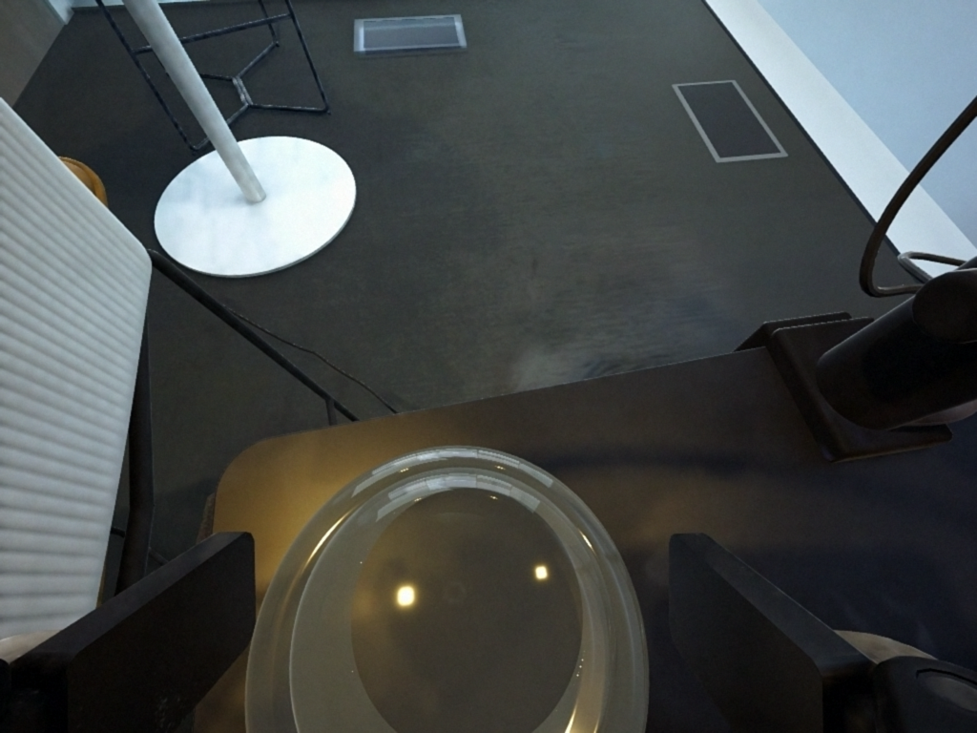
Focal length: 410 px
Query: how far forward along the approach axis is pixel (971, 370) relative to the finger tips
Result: 1.8 centimetres
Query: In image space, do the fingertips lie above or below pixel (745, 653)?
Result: Above
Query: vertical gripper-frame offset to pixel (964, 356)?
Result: Up: 4.5 centimetres
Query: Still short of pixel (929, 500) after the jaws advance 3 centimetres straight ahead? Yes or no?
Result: Yes
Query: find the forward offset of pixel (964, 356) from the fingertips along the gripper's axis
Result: 1.7 centimetres
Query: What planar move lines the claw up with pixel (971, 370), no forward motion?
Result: Right: 13.6 centimetres / up: 4.1 centimetres
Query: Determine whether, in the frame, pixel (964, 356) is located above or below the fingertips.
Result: Above
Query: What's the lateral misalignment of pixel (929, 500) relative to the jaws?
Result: Right: 16.1 centimetres
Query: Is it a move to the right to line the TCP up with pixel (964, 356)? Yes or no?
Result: Yes
